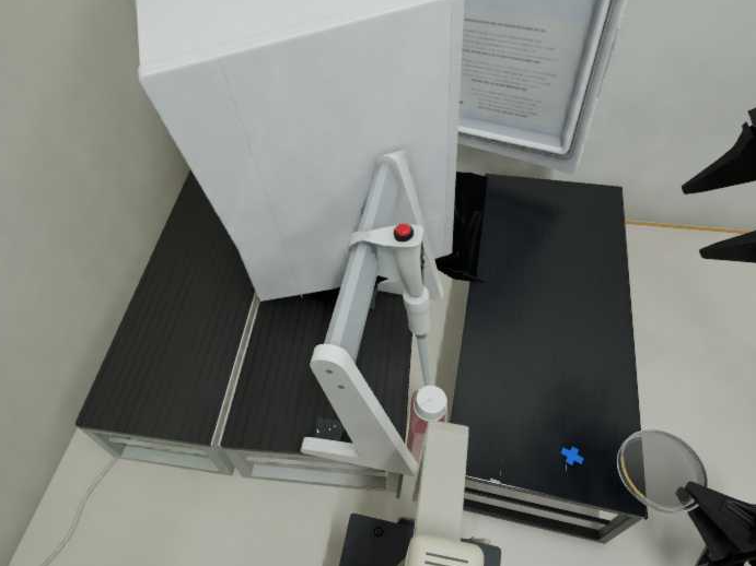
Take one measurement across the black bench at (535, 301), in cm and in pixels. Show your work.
Actual size ≈ 57.6 cm
Edge pixels: (526, 177), (553, 532)
Apparent size = √((553 - 526)² + (532 - 177)²) = 356 px
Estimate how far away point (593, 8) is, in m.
0.678
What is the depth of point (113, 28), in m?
0.826
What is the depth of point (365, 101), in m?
0.546
